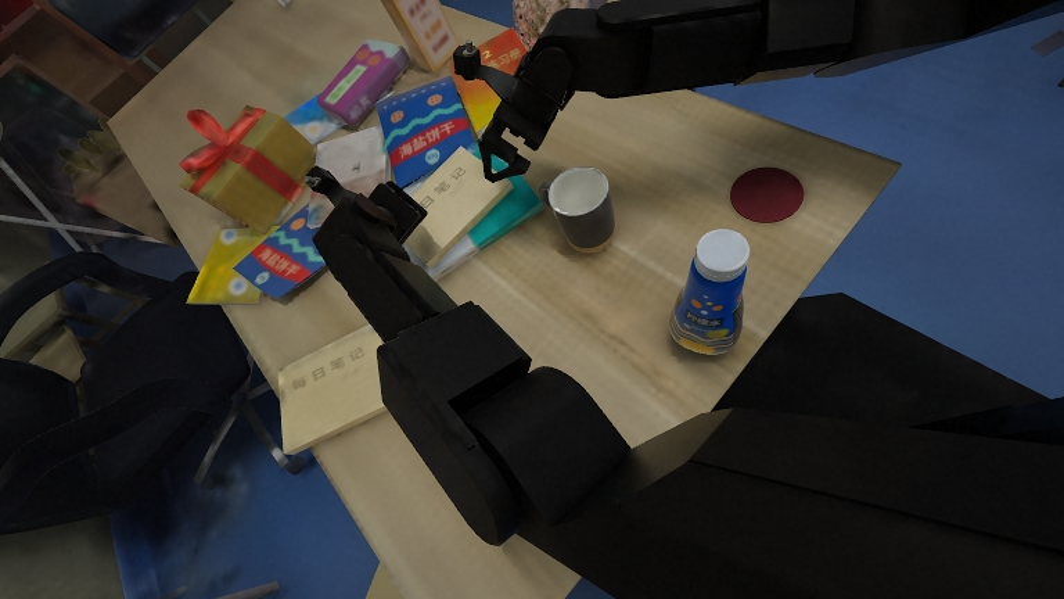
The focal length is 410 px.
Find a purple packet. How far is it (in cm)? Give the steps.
Position in the image: (383, 70)
Endpoints: (331, 117), (393, 44)
Size in the image = √((393 - 331)² + (117 - 44)²) = 96 px
Physical size ≈ 20.9 cm
Depth = focal length × physical size / size in the image = 410 × 20.9 / 96 = 89.3 cm
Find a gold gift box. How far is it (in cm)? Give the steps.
Position in the image: (275, 171)
Endpoints: (212, 206), (269, 112)
Size in the image = √((269 - 212)² + (206 - 112)²) = 110 px
Physical size ≈ 21.0 cm
Depth = focal length × physical size / size in the image = 410 × 21.0 / 110 = 78.3 cm
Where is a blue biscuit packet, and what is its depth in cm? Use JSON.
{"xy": [276, 255], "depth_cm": 77.7}
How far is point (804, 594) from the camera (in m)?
0.13
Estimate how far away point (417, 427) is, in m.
0.32
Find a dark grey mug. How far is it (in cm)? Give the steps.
Position in the image: (579, 194)
Endpoints: (565, 170), (603, 248)
Size in the image = √((603 - 565)² + (248 - 170)²) = 87 px
Physical size ≈ 12.5 cm
Depth = focal length × physical size / size in the image = 410 × 12.5 / 87 = 58.9 cm
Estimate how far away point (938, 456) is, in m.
0.13
